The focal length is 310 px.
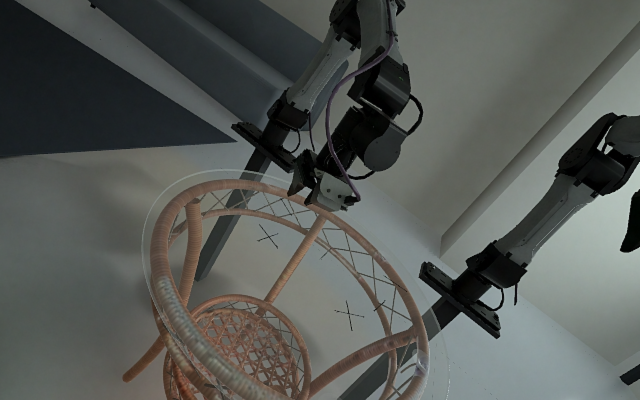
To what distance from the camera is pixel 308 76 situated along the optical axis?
2.342 feet

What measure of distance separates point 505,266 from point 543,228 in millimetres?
104

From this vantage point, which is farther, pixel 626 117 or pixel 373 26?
pixel 626 117

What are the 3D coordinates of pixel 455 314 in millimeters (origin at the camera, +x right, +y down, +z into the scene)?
(320, 270, 740)

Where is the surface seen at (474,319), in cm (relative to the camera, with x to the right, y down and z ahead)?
(34.8, 26.9, 70.7)

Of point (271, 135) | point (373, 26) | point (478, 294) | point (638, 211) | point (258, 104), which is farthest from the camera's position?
point (258, 104)

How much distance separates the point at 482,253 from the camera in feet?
2.268

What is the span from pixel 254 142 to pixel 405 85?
1.536ft

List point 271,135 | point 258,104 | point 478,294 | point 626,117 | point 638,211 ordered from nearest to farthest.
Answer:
point 638,211, point 626,117, point 478,294, point 271,135, point 258,104

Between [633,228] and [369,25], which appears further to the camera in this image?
[369,25]

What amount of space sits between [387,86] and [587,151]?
0.415m

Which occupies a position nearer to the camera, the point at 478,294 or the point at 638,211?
the point at 638,211

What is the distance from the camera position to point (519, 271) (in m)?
0.649

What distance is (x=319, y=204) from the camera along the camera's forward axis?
460mm

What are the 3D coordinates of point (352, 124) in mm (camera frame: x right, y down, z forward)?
(51, -119, 493)

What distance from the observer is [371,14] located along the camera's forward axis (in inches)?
21.37

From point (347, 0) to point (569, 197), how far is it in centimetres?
56.7

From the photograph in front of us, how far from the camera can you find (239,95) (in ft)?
7.683

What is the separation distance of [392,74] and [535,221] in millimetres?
429

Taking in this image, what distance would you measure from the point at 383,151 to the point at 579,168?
423mm

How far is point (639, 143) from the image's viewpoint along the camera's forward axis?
53.1 centimetres

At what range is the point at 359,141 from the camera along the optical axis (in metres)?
0.450

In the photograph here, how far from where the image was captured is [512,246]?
644 mm
